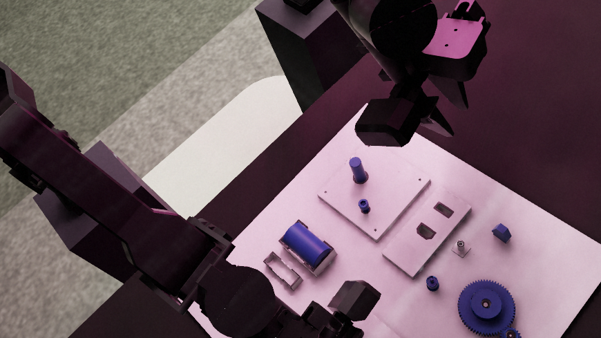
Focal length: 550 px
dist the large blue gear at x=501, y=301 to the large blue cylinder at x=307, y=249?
0.23 metres.
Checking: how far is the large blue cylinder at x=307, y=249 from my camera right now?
0.68 metres.
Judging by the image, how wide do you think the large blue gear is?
0.06 metres.
